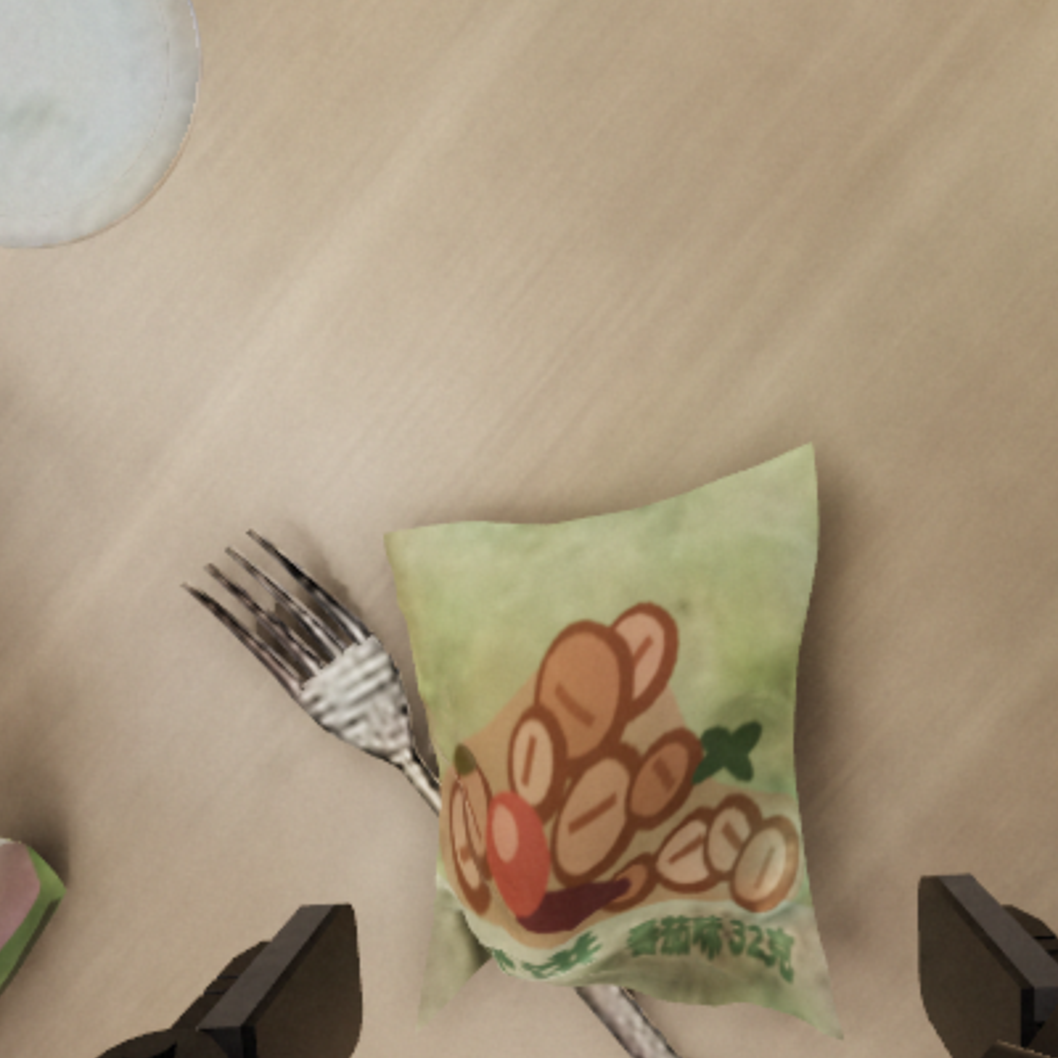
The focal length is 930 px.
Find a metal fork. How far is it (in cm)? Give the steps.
Pixel: (361, 707)
Endpoints: (301, 708), (375, 635)
Span in the image = √((375 - 301)² + (708 - 635)²) = 104 px
Real span ≈ 2.4 cm
Depth = focal length × real span / span in the image = 930 × 2.4 / 104 = 21.5 cm
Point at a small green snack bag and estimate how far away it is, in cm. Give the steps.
Pixel: (667, 773)
Endpoints: (436, 759), (793, 742)
Span in the image = √((793 - 436)² + (759 - 742)²) = 357 px
Real span ≈ 7.4 cm
Depth = focal length × real span / span in the image = 930 × 7.4 / 357 = 19.3 cm
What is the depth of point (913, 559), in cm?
21.3
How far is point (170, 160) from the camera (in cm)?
20.1
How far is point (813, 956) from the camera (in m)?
0.19
